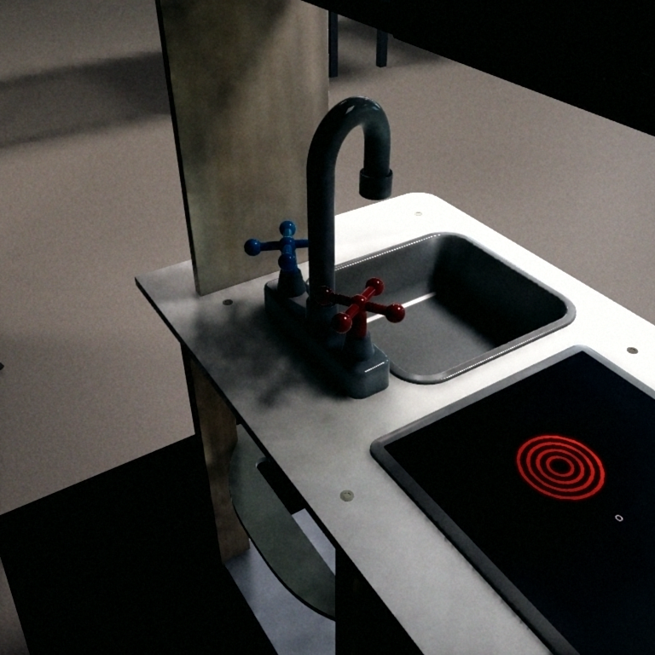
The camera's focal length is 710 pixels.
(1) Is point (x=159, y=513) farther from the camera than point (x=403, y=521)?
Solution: yes
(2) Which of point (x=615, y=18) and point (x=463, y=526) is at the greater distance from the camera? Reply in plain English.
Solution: Of point (x=615, y=18) and point (x=463, y=526), the one with the larger depth is point (x=463, y=526).
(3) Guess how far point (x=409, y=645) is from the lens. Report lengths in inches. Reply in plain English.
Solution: Point (x=409, y=645) lies at roughly 13.4 in from the camera.
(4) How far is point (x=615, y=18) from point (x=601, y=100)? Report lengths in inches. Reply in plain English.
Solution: The direct distance between point (x=615, y=18) and point (x=601, y=100) works out to 0.8 in.
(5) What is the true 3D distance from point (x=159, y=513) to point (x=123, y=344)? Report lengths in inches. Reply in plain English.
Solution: The vector from point (x=159, y=513) to point (x=123, y=344) has a length of 40.5 in.
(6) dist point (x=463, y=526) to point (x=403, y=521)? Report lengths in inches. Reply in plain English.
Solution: Going straight from point (x=463, y=526) to point (x=403, y=521) covers 1.3 in.
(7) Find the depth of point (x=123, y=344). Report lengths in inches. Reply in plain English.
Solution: The scene depth at point (x=123, y=344) is 71.8 in.
